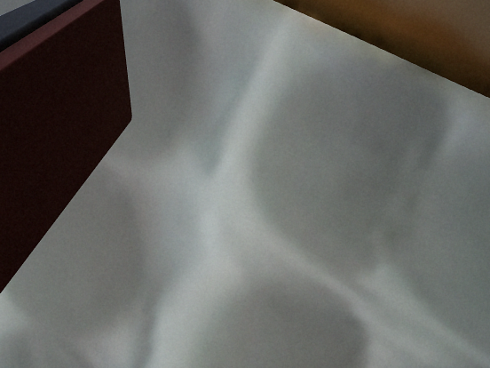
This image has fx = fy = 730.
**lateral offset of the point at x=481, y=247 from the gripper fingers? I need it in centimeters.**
Right: 3.3 centimeters.

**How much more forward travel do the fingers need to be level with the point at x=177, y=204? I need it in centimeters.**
5.1 centimeters.

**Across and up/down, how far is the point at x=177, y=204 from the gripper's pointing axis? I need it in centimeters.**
Left: 4.3 centimeters; down: 5.5 centimeters.

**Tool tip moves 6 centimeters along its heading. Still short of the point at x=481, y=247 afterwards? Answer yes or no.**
No.

